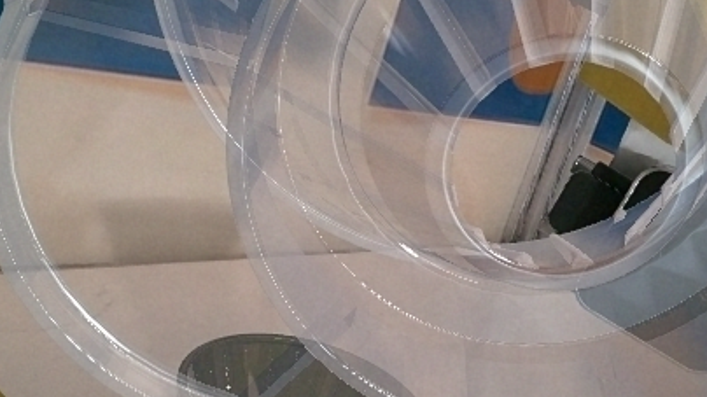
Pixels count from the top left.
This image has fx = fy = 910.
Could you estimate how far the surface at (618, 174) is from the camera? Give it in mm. 239 mm.
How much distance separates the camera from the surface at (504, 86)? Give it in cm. 87 cm.
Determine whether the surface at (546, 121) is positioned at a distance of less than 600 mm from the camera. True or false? False.
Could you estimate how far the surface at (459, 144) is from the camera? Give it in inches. 34 in.
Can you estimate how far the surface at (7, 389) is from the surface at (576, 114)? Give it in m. 0.62 m.
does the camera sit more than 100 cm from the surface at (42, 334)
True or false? False.
